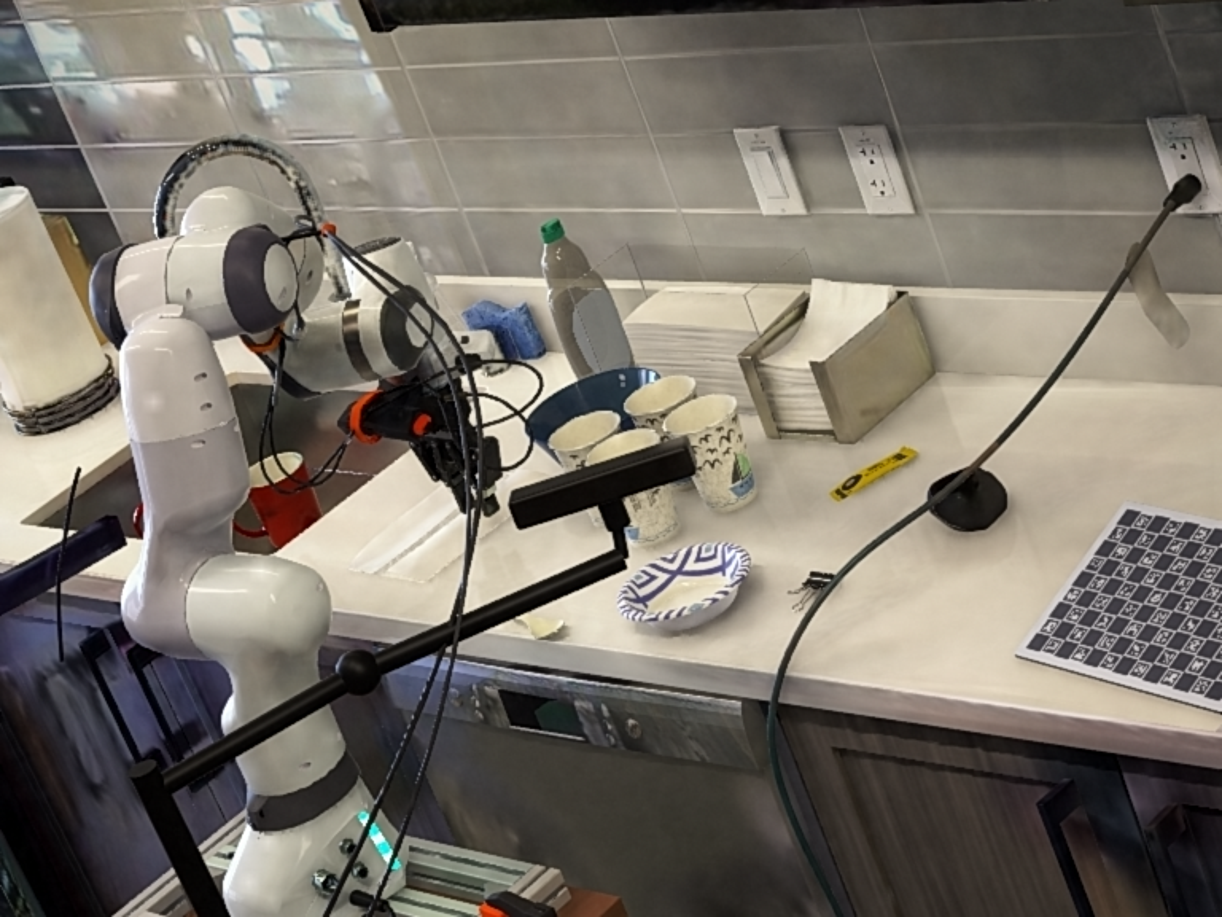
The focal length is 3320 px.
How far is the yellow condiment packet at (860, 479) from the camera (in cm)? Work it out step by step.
Physical size ≈ 10.7 cm
Opposite edges: (832, 496), (912, 449)
Size in pixels = √((912 - 832)² + (496 - 449)²) = 93 px
Depth = focal length · physical size / size in pixels = 3320 · 10.7 / 93 = 382.0 cm
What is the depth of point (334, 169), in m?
4.502
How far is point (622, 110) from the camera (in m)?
4.038
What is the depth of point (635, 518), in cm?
372.2
